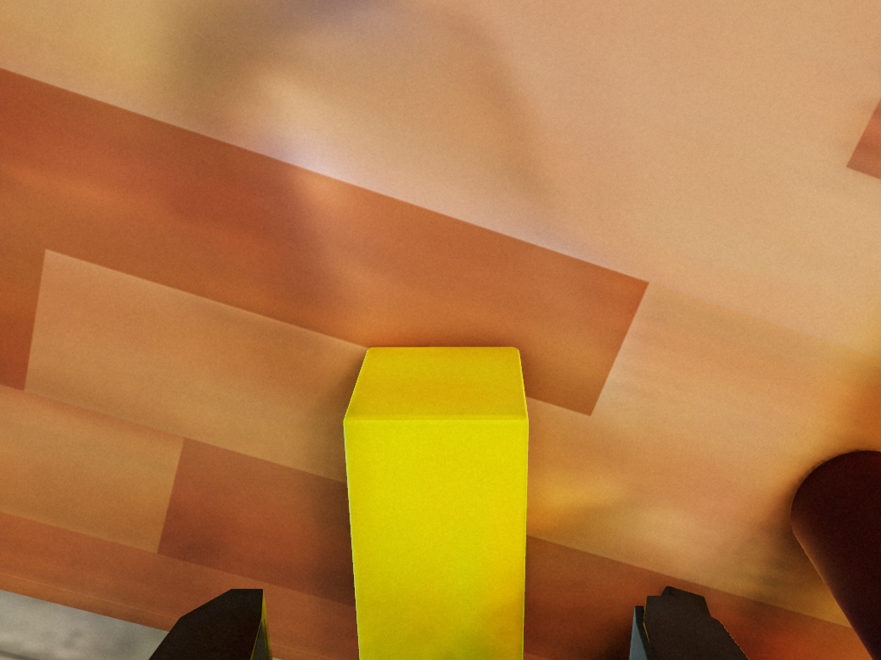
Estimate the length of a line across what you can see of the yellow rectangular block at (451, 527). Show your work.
Real span ≈ 2.9 cm
Edge pixels: (350, 527), (526, 527)
Span in pixels = 526 − 350 = 176 px
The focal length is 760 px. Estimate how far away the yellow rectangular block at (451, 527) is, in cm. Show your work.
Distance = focal length × real span ÷ span in pixels = 760 × 2.9 ÷ 176 = 12.5 cm
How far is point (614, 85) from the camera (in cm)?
12.9
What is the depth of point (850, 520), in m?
0.138
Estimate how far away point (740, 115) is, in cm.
13.1
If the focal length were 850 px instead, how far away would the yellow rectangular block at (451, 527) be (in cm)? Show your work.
Distance = focal length × real span ÷ span in pixels = 850 × 2.9 ÷ 176 = 14.0 cm
